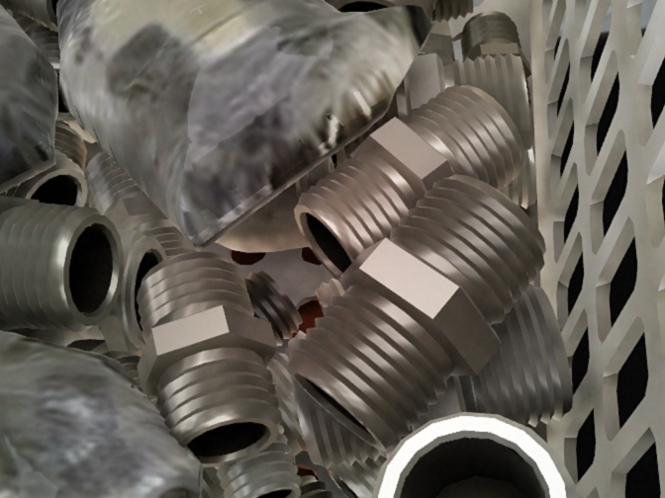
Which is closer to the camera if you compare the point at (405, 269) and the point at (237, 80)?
point at (405, 269)
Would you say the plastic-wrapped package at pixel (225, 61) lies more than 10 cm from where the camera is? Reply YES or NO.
YES
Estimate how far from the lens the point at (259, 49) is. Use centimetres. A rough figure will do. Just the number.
16
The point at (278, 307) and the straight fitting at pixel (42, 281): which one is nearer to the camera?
straight fitting at pixel (42, 281)
